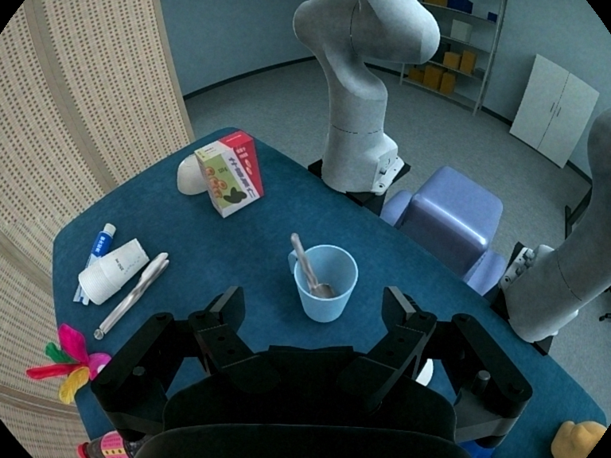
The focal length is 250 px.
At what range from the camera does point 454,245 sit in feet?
1.533

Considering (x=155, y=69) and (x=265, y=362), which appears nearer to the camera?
(x=265, y=362)

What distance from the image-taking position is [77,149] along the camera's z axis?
65.0 centimetres

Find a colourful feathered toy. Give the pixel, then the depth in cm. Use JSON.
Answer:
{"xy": [98, 361], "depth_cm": 27.4}

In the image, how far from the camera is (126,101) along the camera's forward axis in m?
0.749

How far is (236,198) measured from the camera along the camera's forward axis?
497mm

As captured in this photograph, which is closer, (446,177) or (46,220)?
(446,177)

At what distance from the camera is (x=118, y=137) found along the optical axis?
0.799 m

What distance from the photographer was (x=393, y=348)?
71 mm

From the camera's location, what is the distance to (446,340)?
0.089 metres

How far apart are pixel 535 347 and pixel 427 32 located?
0.563m

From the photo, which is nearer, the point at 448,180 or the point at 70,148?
the point at 448,180

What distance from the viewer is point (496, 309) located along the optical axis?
34.1 centimetres

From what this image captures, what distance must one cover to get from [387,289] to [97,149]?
3.744ft

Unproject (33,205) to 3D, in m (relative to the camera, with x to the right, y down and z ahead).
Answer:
(-0.991, -0.085, 0.513)

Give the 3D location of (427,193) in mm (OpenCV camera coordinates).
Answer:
(266, -77, 497)

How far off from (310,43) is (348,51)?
0.067 meters

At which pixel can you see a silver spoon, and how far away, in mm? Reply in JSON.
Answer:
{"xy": [323, 293], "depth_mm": 379}

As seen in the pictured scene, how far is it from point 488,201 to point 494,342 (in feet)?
1.833

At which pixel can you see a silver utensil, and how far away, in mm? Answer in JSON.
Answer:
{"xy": [115, 314], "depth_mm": 345}
